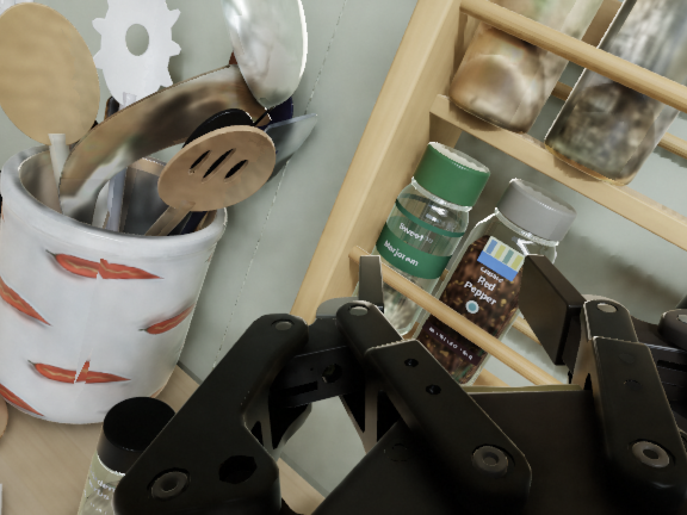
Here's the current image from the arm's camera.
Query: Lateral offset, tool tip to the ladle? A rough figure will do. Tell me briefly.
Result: Estimate: 3 inches left.
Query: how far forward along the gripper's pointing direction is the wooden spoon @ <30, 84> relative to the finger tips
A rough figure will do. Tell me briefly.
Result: 6 inches more.
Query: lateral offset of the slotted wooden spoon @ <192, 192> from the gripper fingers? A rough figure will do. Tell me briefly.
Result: Close to 5 inches left.
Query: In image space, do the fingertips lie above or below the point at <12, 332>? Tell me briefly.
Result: The fingertips appear above the point at <12, 332> in the frame.
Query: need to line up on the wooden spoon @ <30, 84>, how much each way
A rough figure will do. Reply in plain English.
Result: Needs 9 inches left and 2 inches up to point at the wooden spoon @ <30, 84>.
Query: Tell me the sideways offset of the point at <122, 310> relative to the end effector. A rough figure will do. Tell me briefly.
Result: 8 inches left, roughly.
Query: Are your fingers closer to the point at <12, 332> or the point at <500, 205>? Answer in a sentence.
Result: I'd say the point at <500, 205>.
